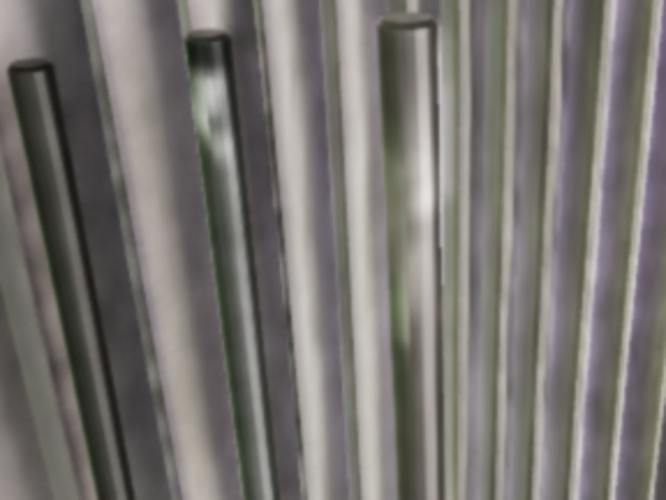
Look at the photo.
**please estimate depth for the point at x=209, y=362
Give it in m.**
0.190 metres, roughly.

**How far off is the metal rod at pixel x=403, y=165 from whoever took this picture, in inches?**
Roughly 4.3 inches from the viewpoint.

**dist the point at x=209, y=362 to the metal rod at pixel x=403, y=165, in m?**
About 0.091 metres.

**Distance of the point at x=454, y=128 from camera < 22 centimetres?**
yes

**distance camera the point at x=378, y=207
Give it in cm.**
About 17.2 centimetres from the camera.

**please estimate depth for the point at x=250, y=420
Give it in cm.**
Roughly 16.9 centimetres.

